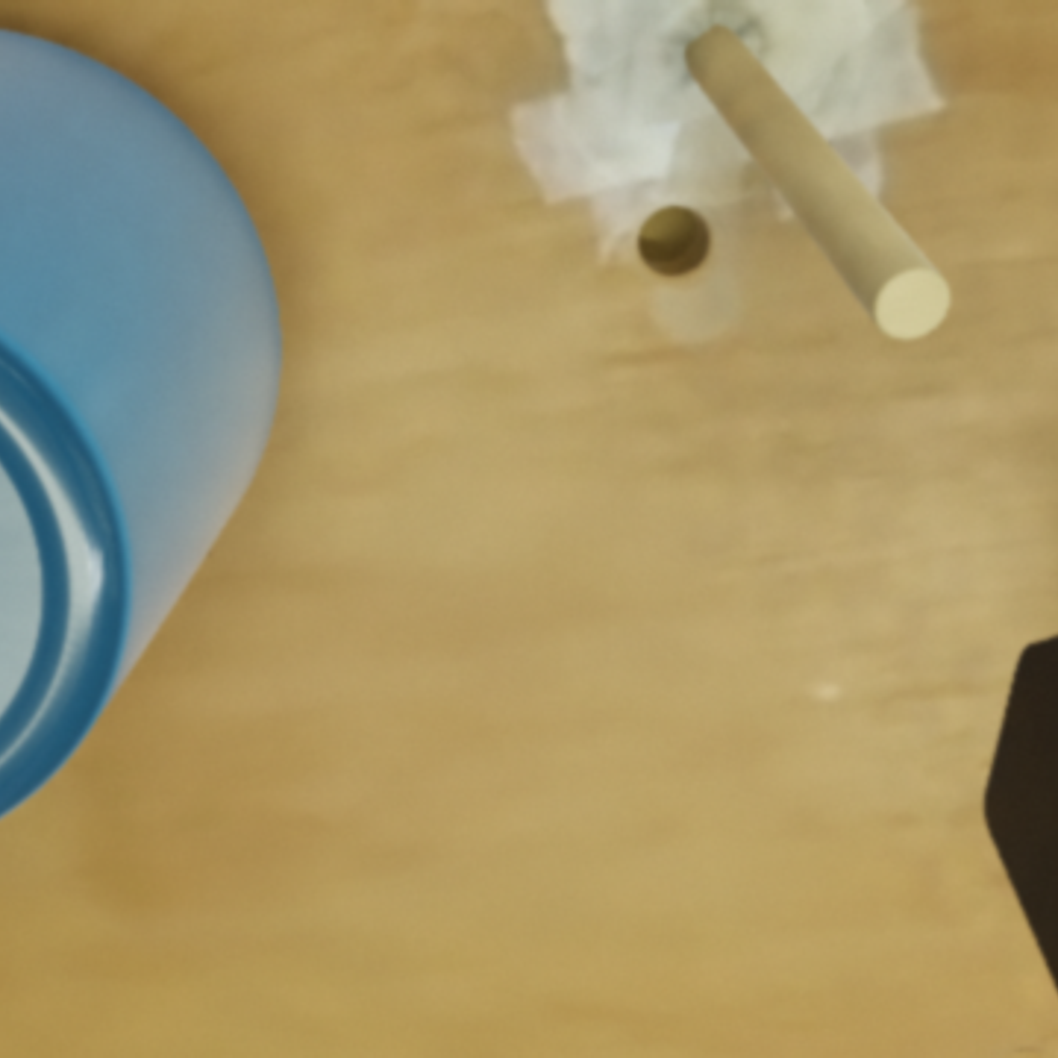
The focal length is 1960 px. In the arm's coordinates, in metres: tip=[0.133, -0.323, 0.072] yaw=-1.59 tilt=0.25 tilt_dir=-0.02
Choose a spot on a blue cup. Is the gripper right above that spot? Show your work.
Blue cup: at (54, 401)
Spot straight below the gripper: (307, 235)
Error right in the picture ≈ -0.020 m
Error up in the picture ≈ 0.003 m
Picture right, in the arm's axes = (cos(yaw), sin(yaw)) = (cos(-1.59), sin(-1.59)) = (-0.019, -1.000)
Picture up, in the arm's axes = (-sin(yaw), cos(yaw)) = (1.000, -0.019)
Move = error right · picture right + error up · picture up = -0.020 · (-0.019, -1.000) + 0.003 · (1.000, -0.019) = (0.003, 0.020) m
Goal = tip + move = (0.133, -0.323) + (0.003, 0.020) = (0.136, -0.303) m
Length of the move = √(0.003² + 0.020²) = 0.02022 m
Lined up (within 0.02 m)? 0.02022 ≥ 0.02, so no
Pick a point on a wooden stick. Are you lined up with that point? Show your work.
Wooden stick: at (756, 89)
Spot straight below the gripper: (307, 235)
Error right in the picture ≈ 0.048 m
Error up in the picture ≈ 0.021 m
Picture right, in the arm's axes = (cos(yaw), sin(yaw)) = (cos(-1.59), sin(-1.59)) = (-0.019, -1.000)
Picture up, in the arm's axes = (-sin(yaw), cos(yaw)) = (1.000, -0.019)
Move = error right · picture right + error up · picture up = 0.048 · (-0.019, -1.000) + 0.021 · (1.000, -0.019) = (0.020, -0.048) m
Goal = tip + move = (0.133, -0.323) + (0.020, -0.048) = (0.153, -0.371) m
Length of the move = √(0.020² + (-0.048)²) = 0.052 m
Lined up (within 0.02 m)? 0.052 ≥ 0.02, so no
